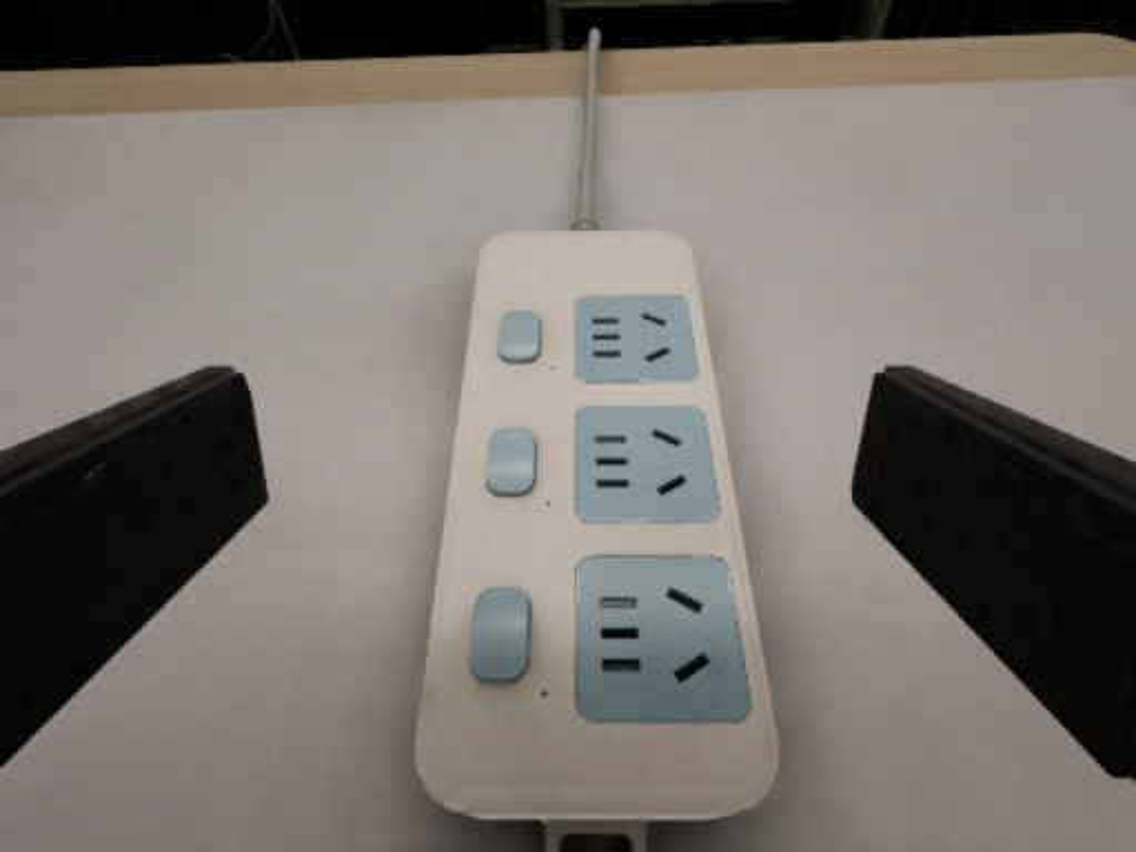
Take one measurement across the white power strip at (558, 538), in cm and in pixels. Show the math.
Physical size ≈ 16.2 cm
Edges: (505, 233), (611, 834)
Size in the image = √((611 - 505)² + (834 - 233)²) = 610 px
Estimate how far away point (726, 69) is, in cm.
35.6
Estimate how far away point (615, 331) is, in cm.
17.2
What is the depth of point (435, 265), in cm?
23.2
